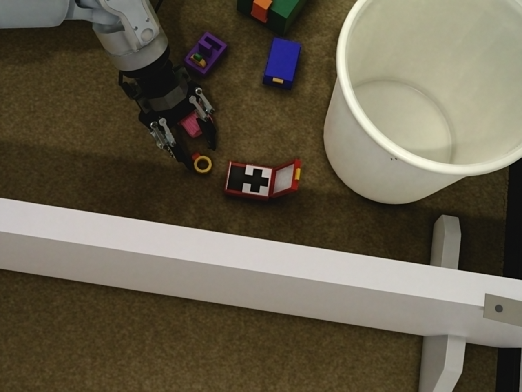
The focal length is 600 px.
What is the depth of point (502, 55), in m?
0.785
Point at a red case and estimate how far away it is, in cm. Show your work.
Pixel: (246, 186)
Edges: (262, 166), (263, 200)
Apparent span = √((263 − 262)² + (200 − 166)²) = 34 px
Real span ≈ 5.2 cm
Distance from the camera = focal length × real span ÷ apparent span = 600 × 5.2 ÷ 34 = 91.8 cm
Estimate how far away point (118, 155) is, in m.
0.903
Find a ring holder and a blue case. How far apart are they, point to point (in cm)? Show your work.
Ring holder: at (210, 46), depth ≈ 91.1 cm
Blue case: at (283, 64), depth ≈ 92.6 cm
Difference in the image plane ≈ 11.3 cm
Depth difference = 92.6 − 91.1 = 1.5 cm
Total distance = √(difference in the image plane² + depth difference²) = √(11.3² + 1.5²) = 11.4 cm
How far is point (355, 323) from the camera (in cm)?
82.8
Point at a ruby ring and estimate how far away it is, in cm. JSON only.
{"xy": [197, 156], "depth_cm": 90.3}
